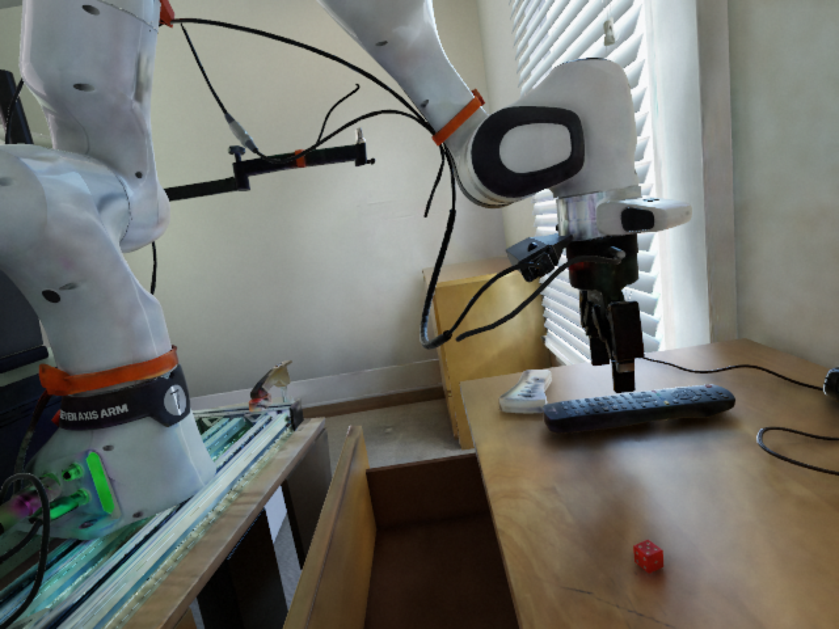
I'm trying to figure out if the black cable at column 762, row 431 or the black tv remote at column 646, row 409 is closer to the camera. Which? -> The black cable
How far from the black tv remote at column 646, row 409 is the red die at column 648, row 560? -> 23.5 cm
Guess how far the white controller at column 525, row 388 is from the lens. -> 66.7 cm
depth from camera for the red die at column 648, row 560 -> 34.2 cm
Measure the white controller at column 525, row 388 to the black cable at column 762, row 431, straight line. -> 27.4 cm
